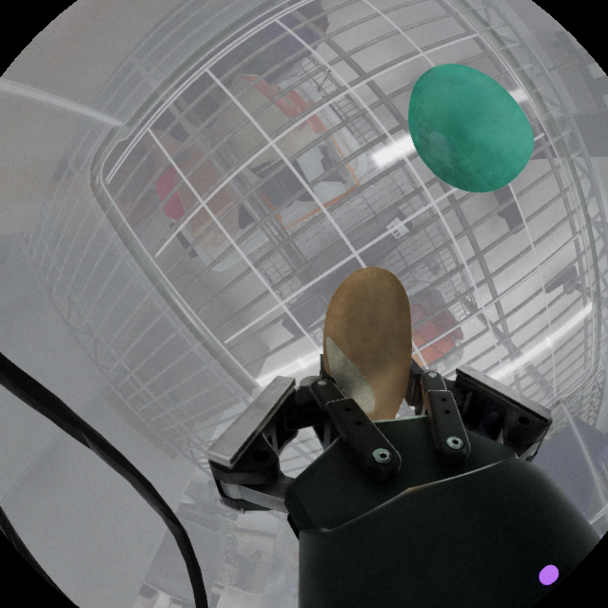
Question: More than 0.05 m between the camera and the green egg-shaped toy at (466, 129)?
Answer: Yes

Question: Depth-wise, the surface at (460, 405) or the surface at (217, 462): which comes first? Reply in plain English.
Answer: The surface at (217, 462) is nearer the lens.

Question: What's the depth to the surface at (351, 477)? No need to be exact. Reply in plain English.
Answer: Close to 0.07 m.

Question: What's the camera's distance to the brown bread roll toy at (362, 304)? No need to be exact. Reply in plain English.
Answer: Approximately 0.12 m.

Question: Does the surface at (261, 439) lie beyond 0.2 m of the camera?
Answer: No

